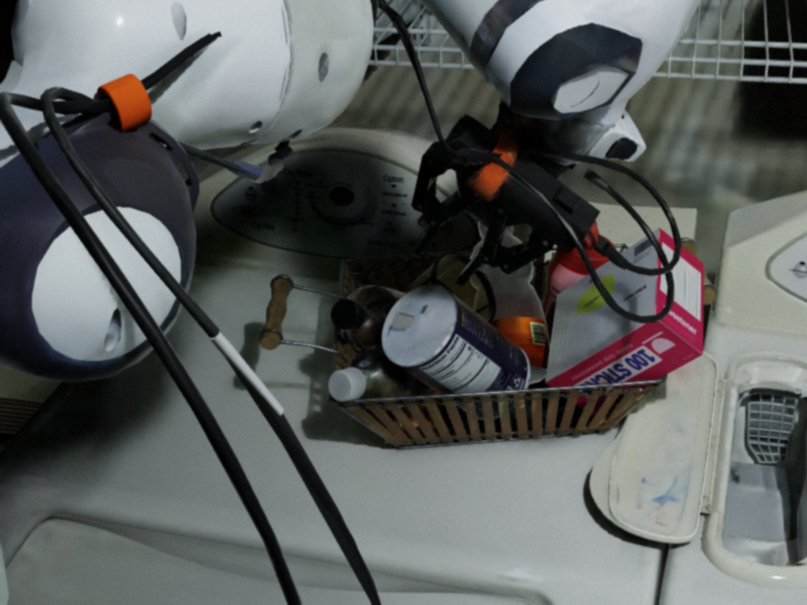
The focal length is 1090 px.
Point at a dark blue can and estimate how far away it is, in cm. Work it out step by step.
Position in the image: (458, 361)
Endpoints: (428, 386), (483, 318)
Span in pixels = sqrt((483 - 428)^2 + (386 - 318)^2) = 87 px
Actual span ≈ 8.3 cm
Distance from the camera = focal length * actual span / span in pixels = 1090 * 8.3 / 87 = 104.0 cm
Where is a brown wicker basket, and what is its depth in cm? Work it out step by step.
Position in the image: (380, 424)
Endpoints: (360, 422), (636, 406)
Span in pixels = sqrt((636 - 360)^2 + (422 - 406)^2) = 276 px
Actual span ≈ 27.2 cm
Distance from the camera = focal length * actual span / span in pixels = 1090 * 27.2 / 276 = 107.4 cm
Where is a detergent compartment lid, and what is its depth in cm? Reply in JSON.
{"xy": [666, 490], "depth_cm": 103.1}
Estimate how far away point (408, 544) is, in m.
1.00
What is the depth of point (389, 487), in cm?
107.0
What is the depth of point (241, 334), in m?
1.29
